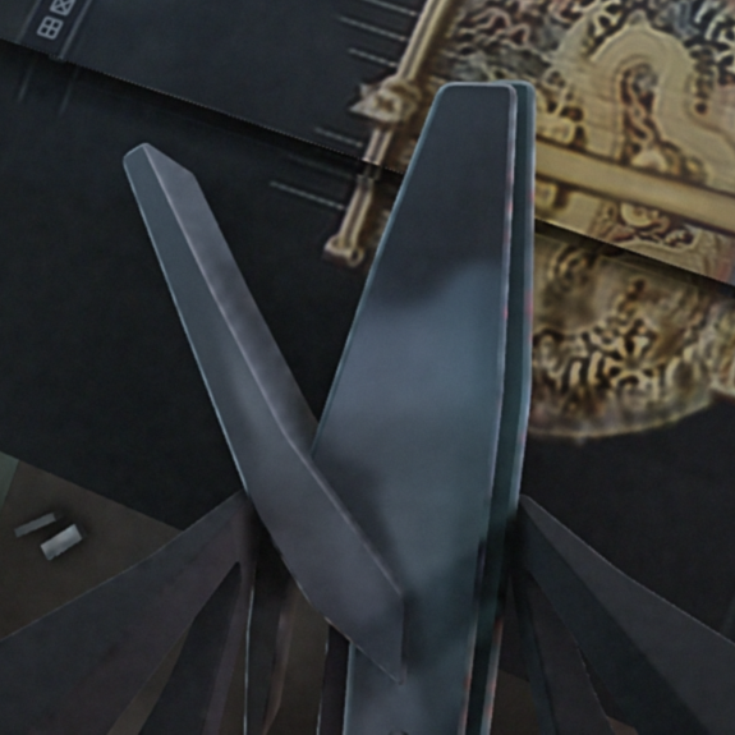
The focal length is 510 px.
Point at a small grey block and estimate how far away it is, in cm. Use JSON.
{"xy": [64, 537], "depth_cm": 28.3}
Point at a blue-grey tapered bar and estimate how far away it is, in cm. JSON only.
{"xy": [347, 497], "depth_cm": 10.0}
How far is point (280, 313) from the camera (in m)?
0.158
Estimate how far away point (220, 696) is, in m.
0.090
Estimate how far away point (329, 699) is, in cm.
10.4
